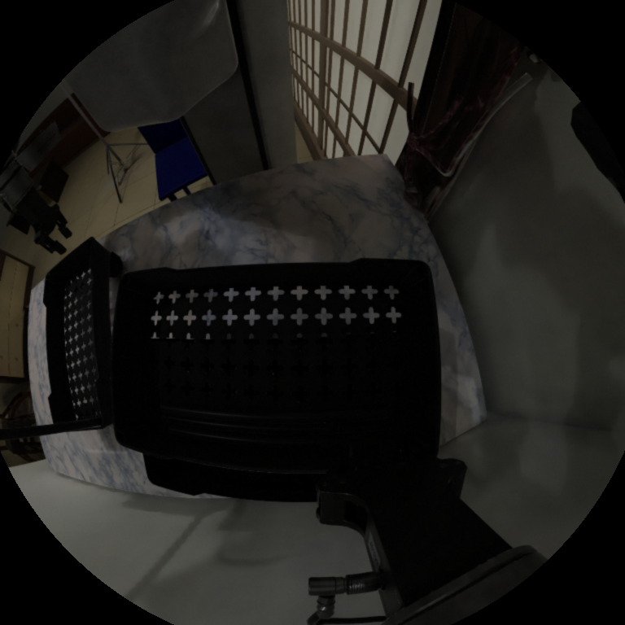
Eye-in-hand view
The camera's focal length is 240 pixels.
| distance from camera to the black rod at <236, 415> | 8.8 inches |
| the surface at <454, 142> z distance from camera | 9.4 inches |
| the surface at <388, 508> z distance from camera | 2.9 inches |
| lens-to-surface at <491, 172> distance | 9.5 inches |
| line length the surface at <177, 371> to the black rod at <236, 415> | 3.5 inches |
